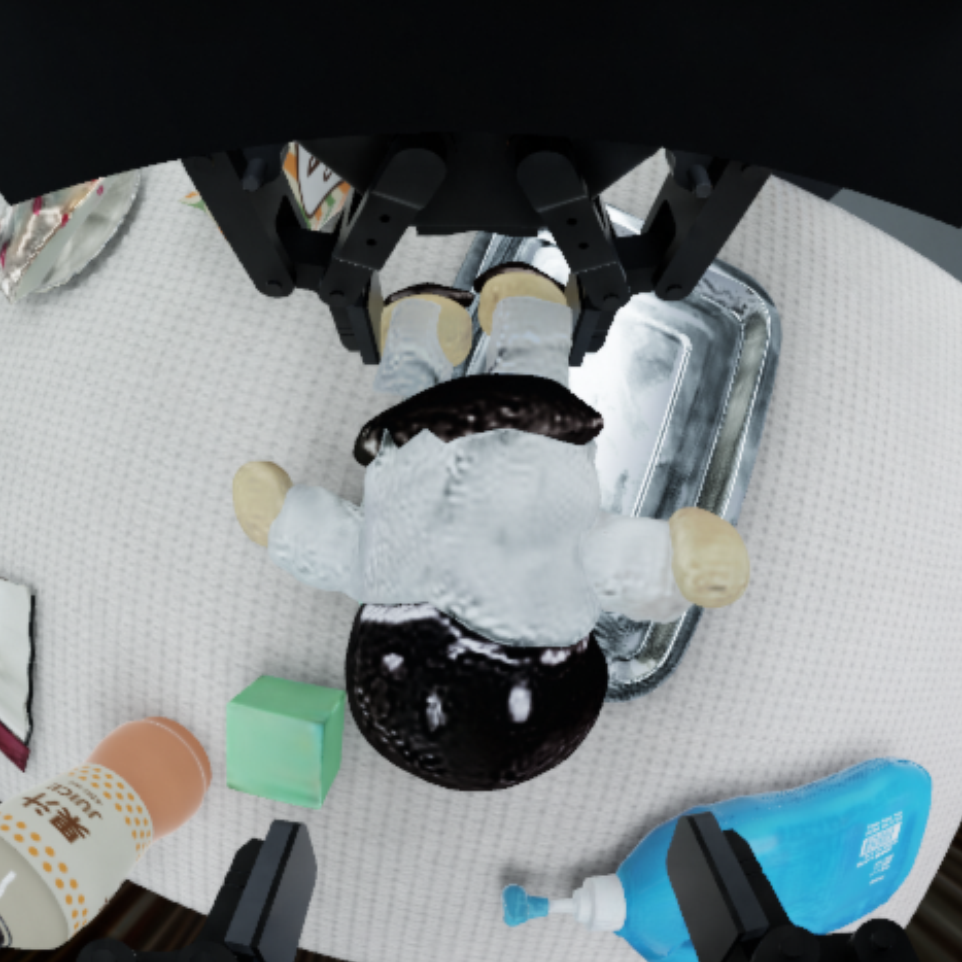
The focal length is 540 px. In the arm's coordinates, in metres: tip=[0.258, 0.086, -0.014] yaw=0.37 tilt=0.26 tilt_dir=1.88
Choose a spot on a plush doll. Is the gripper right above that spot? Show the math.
Plush doll: pixel (445, 538)
Where the gripper would land: (487, 780)
Error right in the image: about -0.012 m
Error up in the image: about 0.071 m
Image right, in the arm's axes = (cos(yaw), sin(yaw)) = (cos(0.37), sin(0.37)) = (0.932, 0.362)
Image up, in the arm's axes = (-sin(yaw), cos(yaw)) = (-0.362, 0.932)
Move = error right * image right + error up * image up = -0.012 * (0.932, 0.362) + 0.071 * (-0.362, 0.932) = (-0.037, 0.062) m
Target = tip + move = (0.258, 0.086) + (-0.037, 0.062) = (0.221, 0.148) m
Length of the move = sqrt((-0.037)^2 + 0.062^2) = 0.072 m
Lined up (within 0.02 m)? 0.072 >= 0.02, so no
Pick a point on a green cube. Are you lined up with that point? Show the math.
Green cube: pixel (283, 761)
Where the gripper would land: (487, 780)
Error right in the image: about -0.093 m
Error up in the image: about -0.042 m (measured in the arm's xy plane; from this camera angle, the point appears above the landing spot)
Image right, in the arm's axes = (cos(yaw), sin(yaw)) = (cos(0.37), sin(0.37)) = (0.932, 0.362)
Image up, in the arm's axes = (-sin(yaw), cos(yaw)) = (-0.362, 0.932)
Move = error right * image right + error up * image up = -0.093 * (0.932, 0.362) + (-0.042) * (-0.362, 0.932) = (-0.071, -0.073) m
Target = tip + move = (0.258, 0.086) + (-0.071, -0.073) = (0.187, 0.013) m
Length of the move = sqrt((-0.071)^2 + (-0.073)^2) = 0.102 m
Lined up (within 0.02 m)? 0.102 >= 0.02, so no
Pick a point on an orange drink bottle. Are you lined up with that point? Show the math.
Orange drink bottle: pixel (165, 779)
Where the gripper would land: (487, 780)
Error right in the image: about -0.163 m
Error up in the image: about -0.067 m
Image right, in the arm's axes = (cos(yaw), sin(yaw)) = (cos(0.37), sin(0.37)) = (0.932, 0.362)
Image up, in the arm's axes = (-sin(yaw), cos(yaw)) = (-0.362, 0.932)
Move = error right * image right + error up * image up = -0.163 * (0.932, 0.362) + (-0.067) * (-0.362, 0.932) = (-0.128, -0.121) m
Target = tip + move = (0.258, 0.086) + (-0.128, -0.121) = (0.130, -0.035) m
Length of the move = sqrt((-0.128)^2 + (-0.121)^2) = 0.176 m
Lined up (within 0.02 m)? 0.176 >= 0.02, so no
